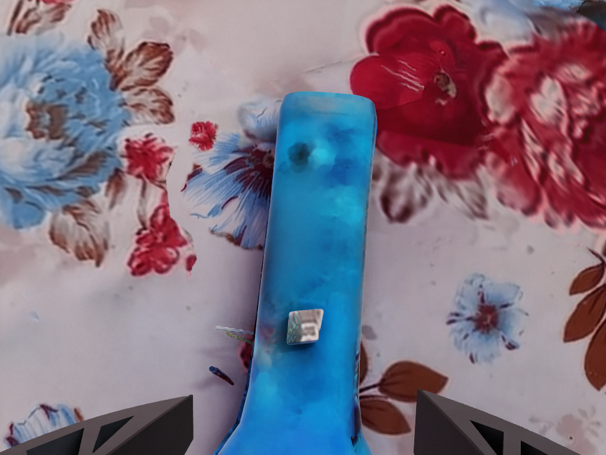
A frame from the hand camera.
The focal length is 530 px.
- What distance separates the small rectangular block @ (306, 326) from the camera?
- 16.7 cm
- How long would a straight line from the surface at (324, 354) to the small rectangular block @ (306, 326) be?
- 1.2 cm
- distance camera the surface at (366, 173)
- 19.1 cm
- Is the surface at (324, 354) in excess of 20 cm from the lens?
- no
